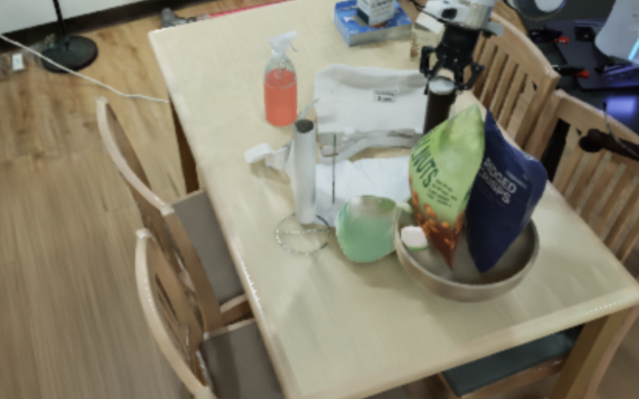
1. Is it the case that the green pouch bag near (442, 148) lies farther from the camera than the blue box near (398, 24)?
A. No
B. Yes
A
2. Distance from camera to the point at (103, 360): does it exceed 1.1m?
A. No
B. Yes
B
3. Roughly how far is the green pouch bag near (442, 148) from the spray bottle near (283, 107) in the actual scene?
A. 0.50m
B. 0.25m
A
